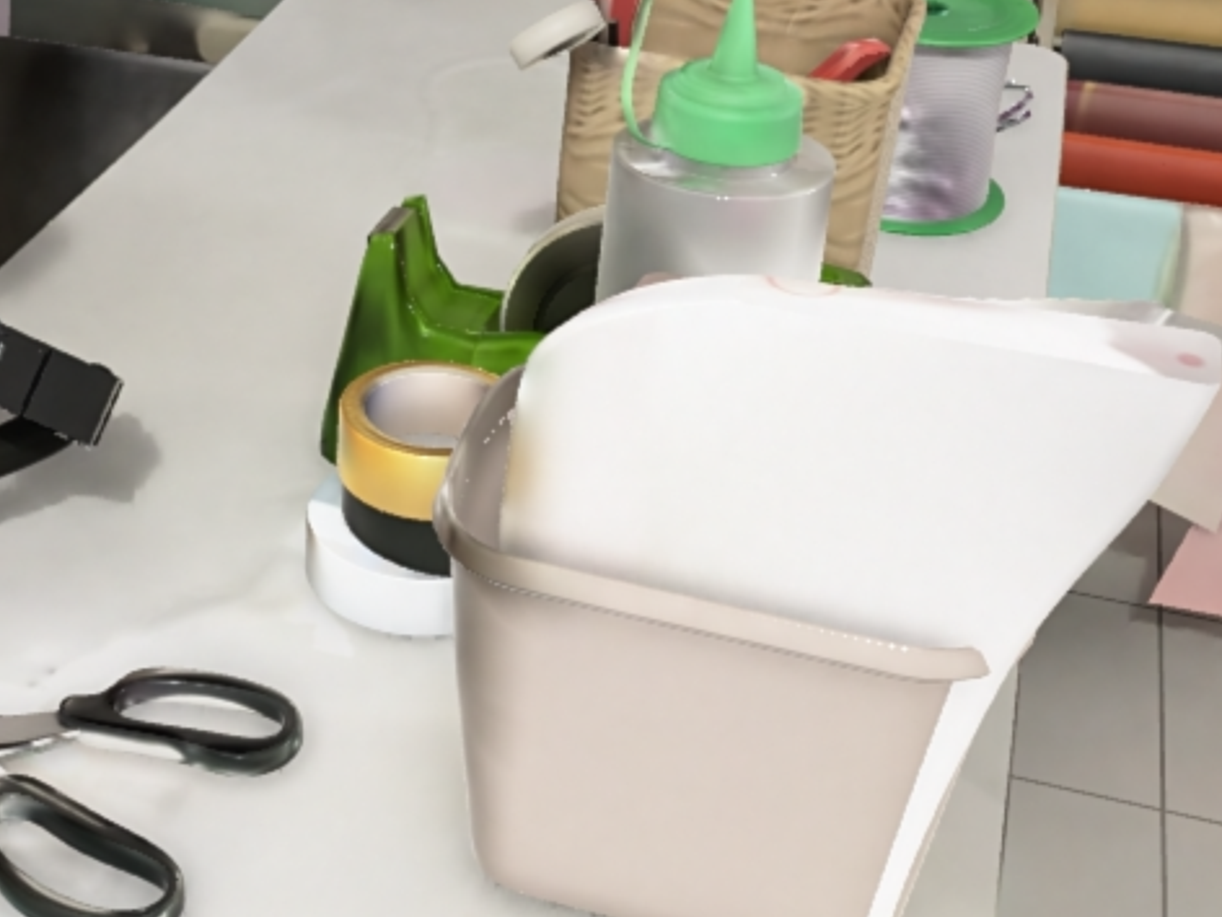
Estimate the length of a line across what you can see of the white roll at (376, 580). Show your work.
Actual size ≈ 6.3 cm
Edge pixels: (305, 513), (434, 634)
Size in pixels = sqrt((434 - 305)^2 + (634 - 513)^2) = 177 px
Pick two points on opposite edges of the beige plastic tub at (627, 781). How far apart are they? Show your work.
Actual size ≈ 13.6 cm
Edge pixels: (453, 586), (887, 860)
Size in pixels = sqrt((887 - 453)^2 + (860 - 586)^2) = 513 px
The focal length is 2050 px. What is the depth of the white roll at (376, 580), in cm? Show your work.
Distance from the camera = focal length * actual size / size in pixels = 2050 * 6.3 / 177 = 73.0 cm
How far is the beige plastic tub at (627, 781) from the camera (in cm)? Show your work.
Distance from the camera = focal length * actual size / size in pixels = 2050 * 13.6 / 513 = 54.3 cm
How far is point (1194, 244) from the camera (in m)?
1.657
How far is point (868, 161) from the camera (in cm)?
78.5
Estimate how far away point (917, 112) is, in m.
0.980
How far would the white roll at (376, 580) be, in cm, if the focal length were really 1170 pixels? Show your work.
Distance from the camera = focal length * actual size / size in pixels = 1170 * 6.3 / 177 = 41.6 cm
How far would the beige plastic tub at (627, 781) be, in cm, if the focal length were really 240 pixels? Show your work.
Distance from the camera = focal length * actual size / size in pixels = 240 * 13.6 / 513 = 6.4 cm
